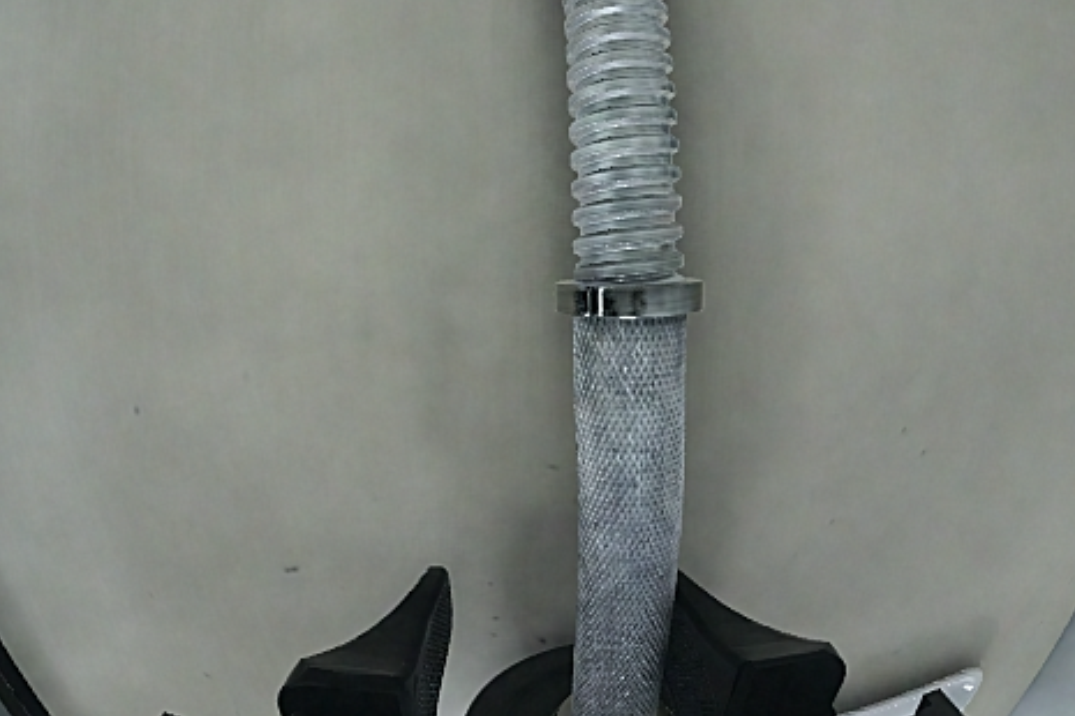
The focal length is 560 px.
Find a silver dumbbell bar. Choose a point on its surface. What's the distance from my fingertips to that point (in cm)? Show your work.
Where the fingertips would meet: pixel (550, 600), depth: about 14.8 cm
Silver dumbbell bar: pixel (641, 264), depth: about 11.1 cm
Ahead = object depth - fingertip depth = 11.1 - 14.8 = -3.7 cm
Right of the fingertips: about 1.5 cm
Down from the fingertips: about -9.7 cm
Straight-line distance = sqrt(ahead^2 + right^2 + down^2) = sqrt((-3.7)^2 + 1.5^2 + (-9.7)^2) = 10.5 cm
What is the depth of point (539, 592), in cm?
17.1
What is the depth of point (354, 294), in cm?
15.0
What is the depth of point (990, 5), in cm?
13.5
